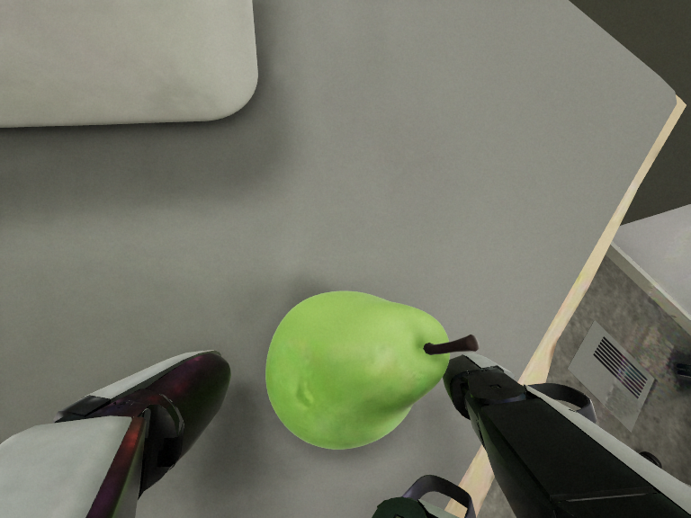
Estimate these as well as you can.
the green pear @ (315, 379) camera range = 97 millimeters
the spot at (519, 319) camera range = 184 millimeters
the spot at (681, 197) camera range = 809 millimeters
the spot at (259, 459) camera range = 140 millimeters
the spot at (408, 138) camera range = 206 millimeters
